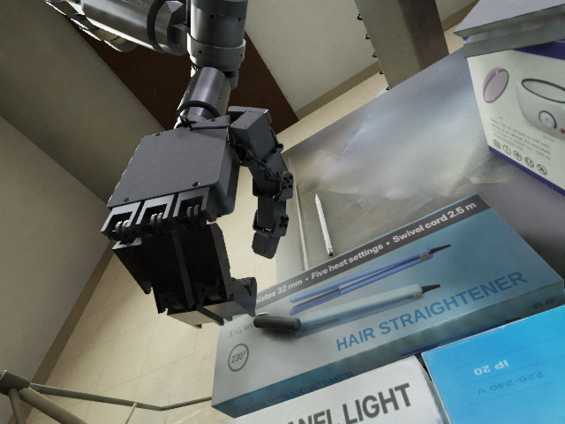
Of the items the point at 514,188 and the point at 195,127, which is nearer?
the point at 195,127

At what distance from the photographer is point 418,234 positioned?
0.972ft

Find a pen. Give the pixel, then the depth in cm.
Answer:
(319, 207), 49.2 cm

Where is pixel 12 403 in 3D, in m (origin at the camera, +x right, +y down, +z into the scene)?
(-0.565, 0.400, 0.670)

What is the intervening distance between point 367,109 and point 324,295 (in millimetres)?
461

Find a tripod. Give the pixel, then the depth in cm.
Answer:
(15,390), 69.2 cm

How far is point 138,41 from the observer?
0.428m

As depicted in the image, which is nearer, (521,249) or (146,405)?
(521,249)

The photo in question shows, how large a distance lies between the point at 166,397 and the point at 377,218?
4.453ft

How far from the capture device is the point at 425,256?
0.276m

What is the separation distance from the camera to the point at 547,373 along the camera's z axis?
0.572 feet

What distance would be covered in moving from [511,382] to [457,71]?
54.1 centimetres

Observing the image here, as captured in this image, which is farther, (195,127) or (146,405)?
(146,405)

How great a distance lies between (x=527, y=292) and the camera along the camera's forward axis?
0.708 ft

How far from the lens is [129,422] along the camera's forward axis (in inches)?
53.77

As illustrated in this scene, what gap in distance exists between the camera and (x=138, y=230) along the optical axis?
0.237m

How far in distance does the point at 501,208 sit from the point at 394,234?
0.123 metres

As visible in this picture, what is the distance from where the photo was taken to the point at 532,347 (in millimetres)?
186

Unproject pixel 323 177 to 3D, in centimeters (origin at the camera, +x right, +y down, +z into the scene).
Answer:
(7.1, -6.1, 55.7)
